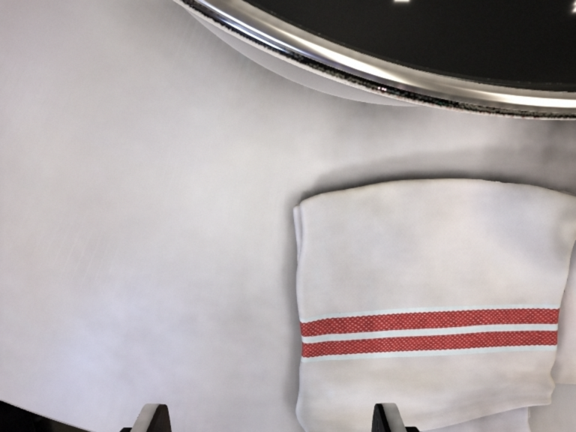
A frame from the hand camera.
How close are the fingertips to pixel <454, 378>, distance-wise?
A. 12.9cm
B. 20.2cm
A
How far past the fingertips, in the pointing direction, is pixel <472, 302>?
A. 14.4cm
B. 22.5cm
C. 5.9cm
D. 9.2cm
C
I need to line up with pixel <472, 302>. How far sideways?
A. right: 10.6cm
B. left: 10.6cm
A
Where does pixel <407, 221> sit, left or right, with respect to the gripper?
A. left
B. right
B
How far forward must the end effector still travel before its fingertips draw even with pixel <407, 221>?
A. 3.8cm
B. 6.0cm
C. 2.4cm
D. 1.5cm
B
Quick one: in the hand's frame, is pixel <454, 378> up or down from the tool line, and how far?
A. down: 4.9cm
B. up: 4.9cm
A
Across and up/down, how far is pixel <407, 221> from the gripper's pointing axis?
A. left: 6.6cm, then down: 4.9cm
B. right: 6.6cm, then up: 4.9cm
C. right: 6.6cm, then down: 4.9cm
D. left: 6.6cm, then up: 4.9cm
B
